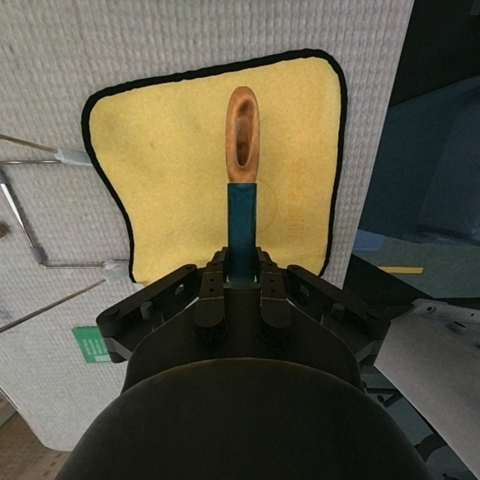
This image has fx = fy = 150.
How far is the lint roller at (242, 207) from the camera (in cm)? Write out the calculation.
Actual size ≈ 15.7 cm
Endpoints: (242, 86), (242, 281)
Size in pixels = 281 - 86 = 195 px
Depth = focal length * actual size / size in pixels = 150 * 15.7 / 195 = 12.1 cm
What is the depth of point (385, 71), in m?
0.156
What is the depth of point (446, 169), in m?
0.231
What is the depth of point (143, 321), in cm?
7.2
